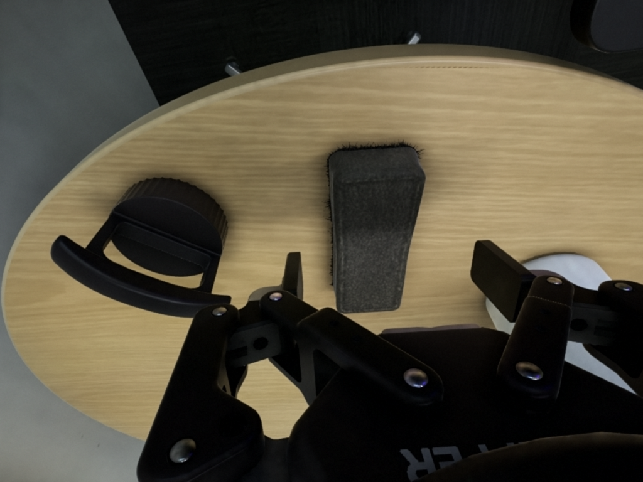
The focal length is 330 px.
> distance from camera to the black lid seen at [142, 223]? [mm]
193 millimeters
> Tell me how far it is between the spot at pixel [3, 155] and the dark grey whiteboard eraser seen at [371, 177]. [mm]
490 millimeters
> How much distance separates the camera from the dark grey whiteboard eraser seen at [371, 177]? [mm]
169 millimeters
